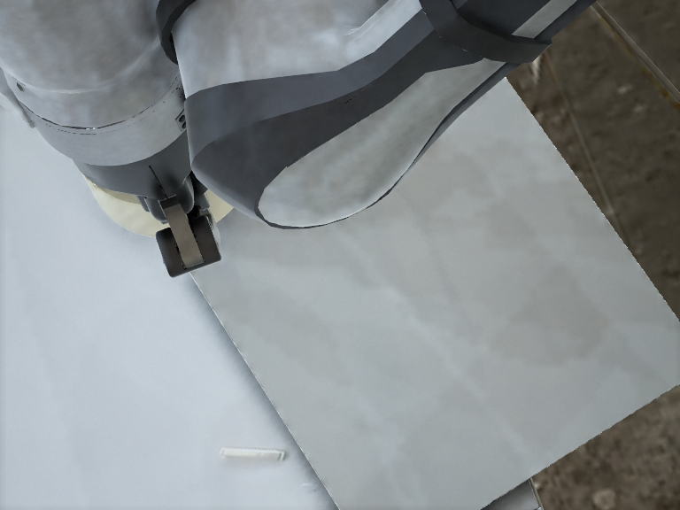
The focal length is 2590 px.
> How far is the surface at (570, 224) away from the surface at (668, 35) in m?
About 1.39 m apart.
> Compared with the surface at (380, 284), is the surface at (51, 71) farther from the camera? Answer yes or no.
no
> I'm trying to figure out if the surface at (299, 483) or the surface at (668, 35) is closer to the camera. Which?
That's the surface at (299, 483).
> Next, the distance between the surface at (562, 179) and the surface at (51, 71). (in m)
Approximately 0.39 m.
